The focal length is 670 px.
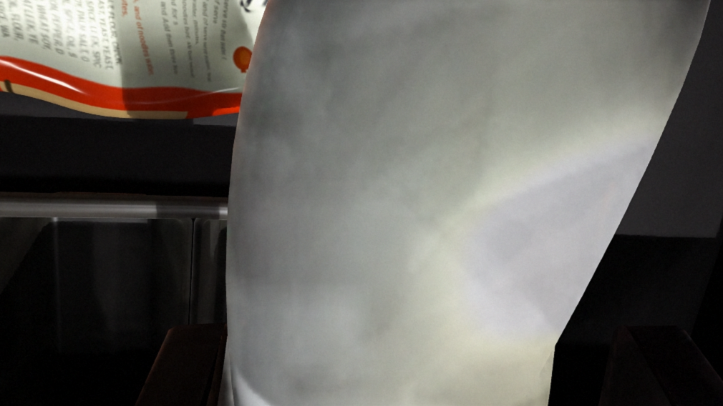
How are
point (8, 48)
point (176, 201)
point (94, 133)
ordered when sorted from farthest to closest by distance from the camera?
point (94, 133) → point (176, 201) → point (8, 48)

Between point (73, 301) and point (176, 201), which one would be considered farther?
point (73, 301)

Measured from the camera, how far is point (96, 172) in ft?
0.84

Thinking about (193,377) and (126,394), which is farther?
(126,394)

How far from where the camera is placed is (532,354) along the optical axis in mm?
61

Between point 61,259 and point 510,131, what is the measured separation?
24.9 cm

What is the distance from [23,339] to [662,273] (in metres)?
0.29

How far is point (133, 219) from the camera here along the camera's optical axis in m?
0.26

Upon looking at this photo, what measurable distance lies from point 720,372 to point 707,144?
0.375ft

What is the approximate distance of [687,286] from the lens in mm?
342

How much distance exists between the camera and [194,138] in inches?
10.19

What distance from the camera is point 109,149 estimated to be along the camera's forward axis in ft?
0.83

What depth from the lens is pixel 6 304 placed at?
0.757 ft

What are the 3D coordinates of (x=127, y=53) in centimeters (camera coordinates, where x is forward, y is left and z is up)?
(20.7, 7.2, 4.6)

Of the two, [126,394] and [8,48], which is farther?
[126,394]

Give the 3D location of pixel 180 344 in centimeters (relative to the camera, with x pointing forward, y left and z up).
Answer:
(6.8, 1.8, -1.4)

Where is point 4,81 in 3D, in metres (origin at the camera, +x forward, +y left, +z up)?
(0.204, 0.108, 0.037)

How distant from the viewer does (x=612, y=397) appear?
0.246 feet

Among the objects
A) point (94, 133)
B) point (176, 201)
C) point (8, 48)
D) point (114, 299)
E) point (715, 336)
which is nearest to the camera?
point (8, 48)

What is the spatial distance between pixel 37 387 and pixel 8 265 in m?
0.06

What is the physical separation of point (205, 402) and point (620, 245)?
0.29 m

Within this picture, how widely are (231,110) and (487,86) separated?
0.597ft

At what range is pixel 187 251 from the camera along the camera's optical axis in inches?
9.08
